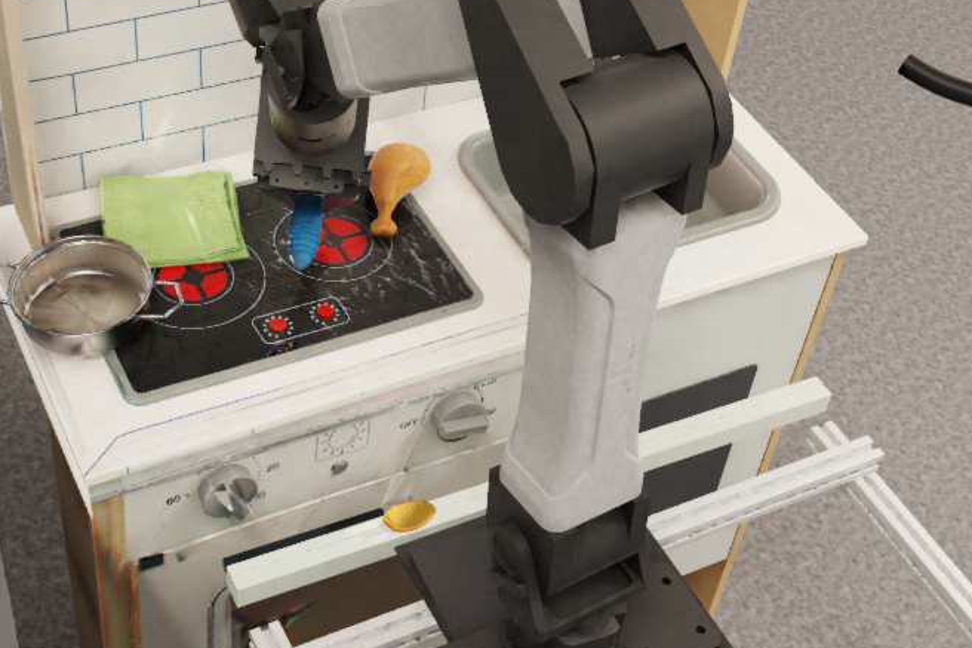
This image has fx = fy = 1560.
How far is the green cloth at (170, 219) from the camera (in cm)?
118.1
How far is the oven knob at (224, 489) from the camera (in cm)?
111.1
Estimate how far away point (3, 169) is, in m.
2.20
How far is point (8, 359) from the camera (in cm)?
195.0
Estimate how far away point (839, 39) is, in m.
2.64
